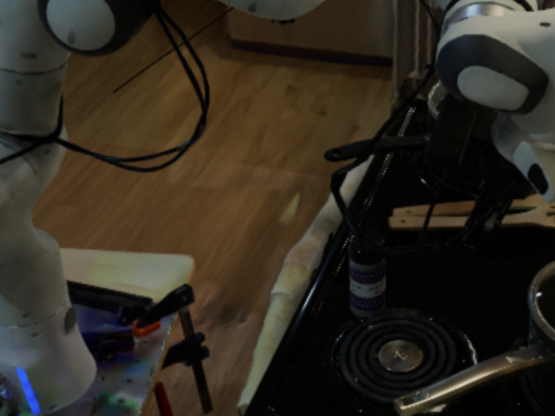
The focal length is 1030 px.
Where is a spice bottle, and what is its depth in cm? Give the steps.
Position in the image: (372, 276)
Endpoints: (350, 286), (385, 286)
Size in pixels = 385 - 350 = 35 px
Real size ~ 4.4 cm
Depth = focal length * real size / size in pixels = 1030 * 4.4 / 35 = 129.5 cm
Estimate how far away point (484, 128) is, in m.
1.125
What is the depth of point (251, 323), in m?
2.649
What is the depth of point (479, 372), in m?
1.070
